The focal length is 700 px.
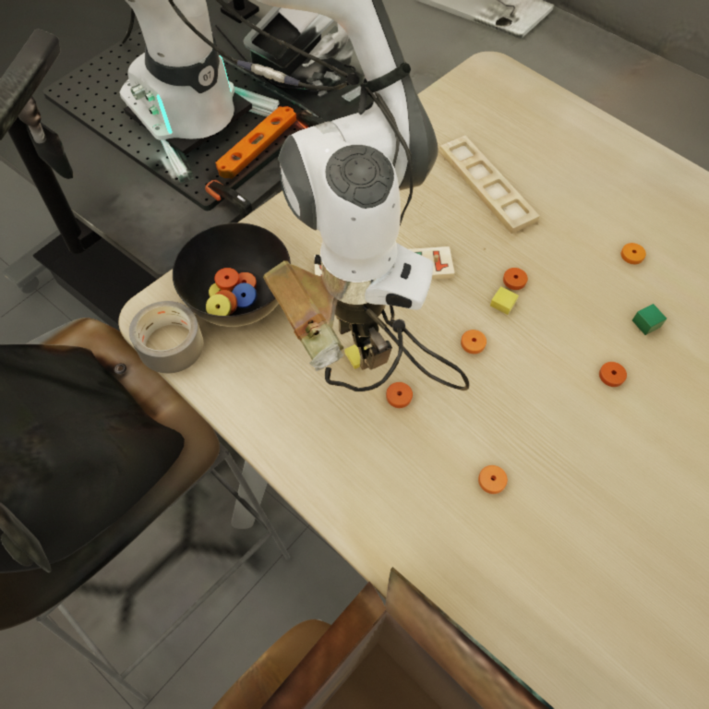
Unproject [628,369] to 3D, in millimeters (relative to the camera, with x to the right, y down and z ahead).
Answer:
(395, 22, 1008)

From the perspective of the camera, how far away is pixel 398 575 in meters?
0.796

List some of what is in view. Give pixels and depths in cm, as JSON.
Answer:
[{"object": "grey tape roll", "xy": [165, 363], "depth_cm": 96.9}, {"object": "wooden tray", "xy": [522, 212], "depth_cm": 115.0}, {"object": "orange ring", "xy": [611, 371], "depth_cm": 99.4}, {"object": "spirit level", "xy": [240, 151], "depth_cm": 125.3}]

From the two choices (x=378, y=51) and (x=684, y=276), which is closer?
(x=378, y=51)

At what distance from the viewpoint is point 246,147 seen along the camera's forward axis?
1.259m

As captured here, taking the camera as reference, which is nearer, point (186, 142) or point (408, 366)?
point (408, 366)

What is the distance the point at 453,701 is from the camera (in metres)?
0.901

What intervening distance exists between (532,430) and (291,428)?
0.330 meters

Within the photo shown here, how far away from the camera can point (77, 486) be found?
1033 millimetres

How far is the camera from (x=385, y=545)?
875mm

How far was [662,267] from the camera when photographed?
3.618 feet

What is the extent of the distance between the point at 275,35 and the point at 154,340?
2.344 ft

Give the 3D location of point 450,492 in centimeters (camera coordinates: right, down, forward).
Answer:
(12.5, 18.0, 91.1)

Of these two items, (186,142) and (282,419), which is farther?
(186,142)

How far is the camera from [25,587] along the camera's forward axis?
107.5 centimetres

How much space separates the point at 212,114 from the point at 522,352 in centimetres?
68.4

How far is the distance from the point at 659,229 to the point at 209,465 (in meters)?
0.853

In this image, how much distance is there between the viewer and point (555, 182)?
46.95 inches
